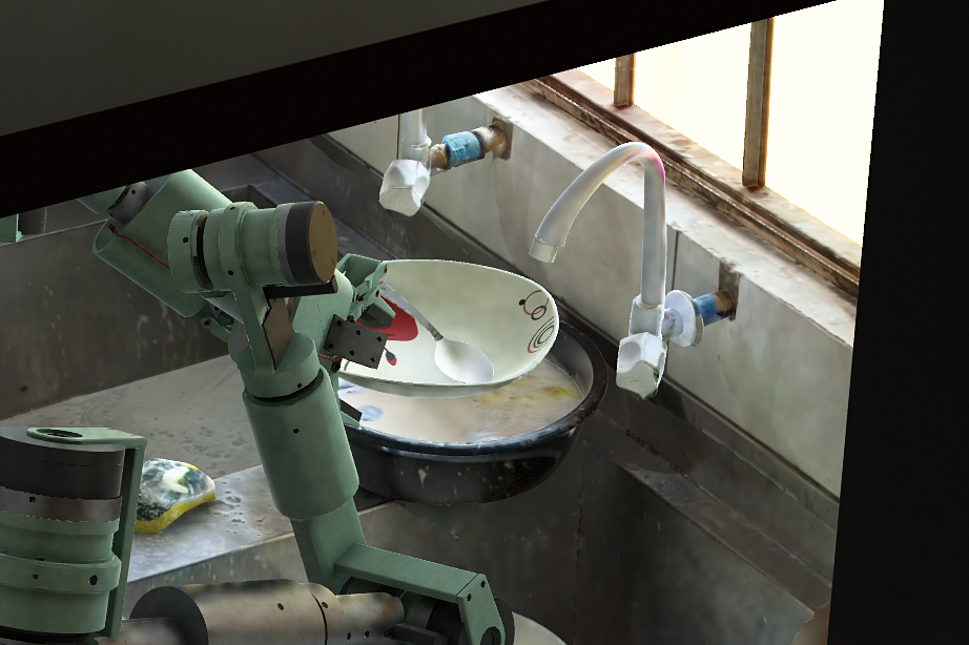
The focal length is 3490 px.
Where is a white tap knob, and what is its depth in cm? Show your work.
Position in the image: (408, 200)
Endpoints: (394, 218), (412, 159)
Apparent size = √((412 − 394)² + (218 − 159)²) = 62 px
Real size ≈ 5.7 cm
Distance = focal length × real size ÷ apparent size = 3490 × 5.7 ÷ 62 = 320.9 cm
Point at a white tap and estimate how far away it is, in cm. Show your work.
Position in the image: (699, 310)
Endpoints: (681, 291), (681, 346)
Apparent size = 346 − 291 = 55 px
Real size ≈ 4.8 cm
Distance = focal length × real size ÷ apparent size = 3490 × 4.8 ÷ 55 = 304.6 cm
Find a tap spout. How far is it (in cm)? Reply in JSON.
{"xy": [654, 215], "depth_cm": 287.7}
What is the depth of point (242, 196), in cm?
362.6
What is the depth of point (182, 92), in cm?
137.6
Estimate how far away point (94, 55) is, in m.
1.404
